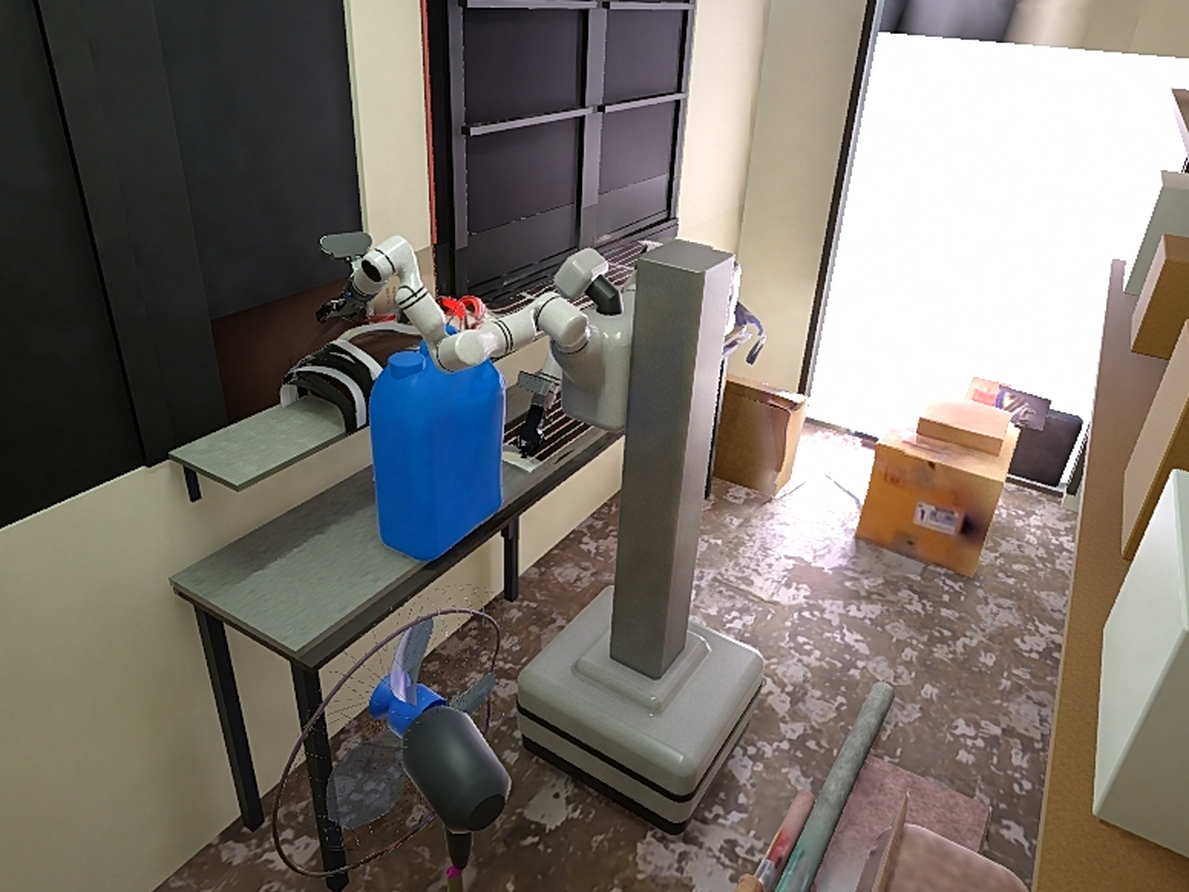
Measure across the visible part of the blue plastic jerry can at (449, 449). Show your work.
True size ≈ 30.5 cm
Opposite edges: (372, 449), (502, 449)
Size in the image = 502 − 372 = 130 px
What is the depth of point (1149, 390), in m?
1.506
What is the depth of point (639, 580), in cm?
205.8
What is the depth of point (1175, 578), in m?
0.672
